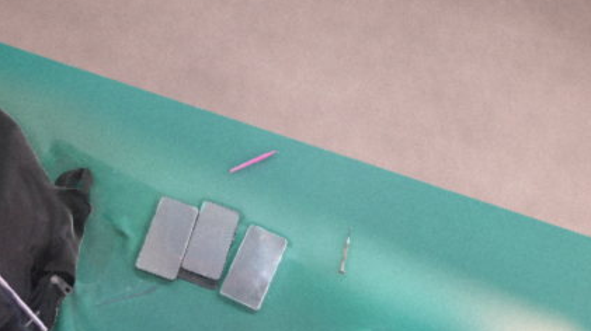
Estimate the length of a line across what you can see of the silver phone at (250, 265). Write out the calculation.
Real size ~ 7.5 cm
Opposite edges: (234, 258), (272, 276)
Size in pixels = sqrt((272 - 234)**2 + (276 - 258)**2) = 42 px
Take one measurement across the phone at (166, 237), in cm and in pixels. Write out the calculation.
Real size ~ 7.8 cm
Opposite edges: (147, 231), (187, 245)
Size in pixels = sqrt((187 - 147)**2 + (245 - 231)**2) = 42 px
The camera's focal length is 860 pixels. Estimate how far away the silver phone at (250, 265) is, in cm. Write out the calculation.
Depth = focal length * real size / size in pixels = 860 * 7.5 / 42 = 153.6 cm
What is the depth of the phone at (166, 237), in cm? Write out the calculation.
Depth = focal length * real size / size in pixels = 860 * 7.8 / 42 = 159.7 cm
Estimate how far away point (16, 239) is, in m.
1.45
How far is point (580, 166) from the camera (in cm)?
290.2
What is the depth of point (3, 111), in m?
1.65
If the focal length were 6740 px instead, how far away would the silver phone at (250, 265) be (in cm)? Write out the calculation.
Depth = focal length * real size / size in pixels = 6740 * 7.5 / 42 = 1203.6 cm
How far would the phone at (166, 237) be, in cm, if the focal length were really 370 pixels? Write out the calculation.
Depth = focal length * real size / size in pixels = 370 * 7.8 / 42 = 68.7 cm
